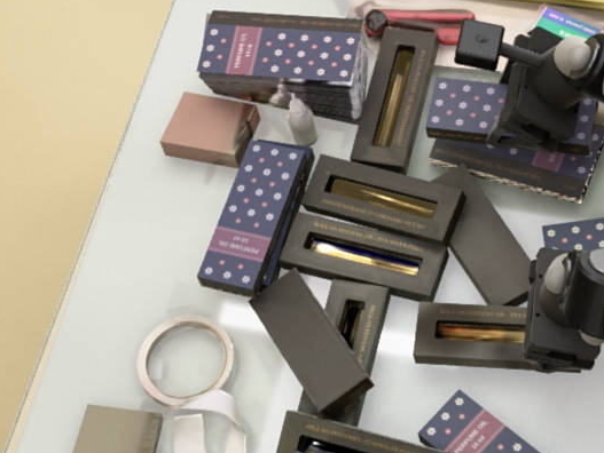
400 centimetres — is the flat sleeve at (330, 60) closer than that to the camera? yes
What is the depth value of the gold bottle at (400, 84)? In cm, please. Say it as you would aloud. two hundred twenty-seven centimetres
Compared with the spot at (421, 285), is the spot at (96, 105) closer to the camera? no
Checking: how far is the spot at (238, 276) from my camera right now? In cm, please. Say it as you would aloud. two hundred seventeen centimetres
How far from the camera would you say the spot at (507, 30) is? In cm, please. Say it as you would aloud. two hundred thirty centimetres
How distant is the gold bottle at (400, 84) from the spot at (421, 285)? In cm, please. Say it as you would aloud. twenty-four centimetres
what is distance of the spot at (432, 295) to the camera
In cm, please. Say it as you would aloud. two hundred sixteen centimetres
How much distance lies between the flat sleeve at (330, 60) and the spot at (212, 263), point to point? In cm, please. Say it as you would aloud. twenty-five centimetres
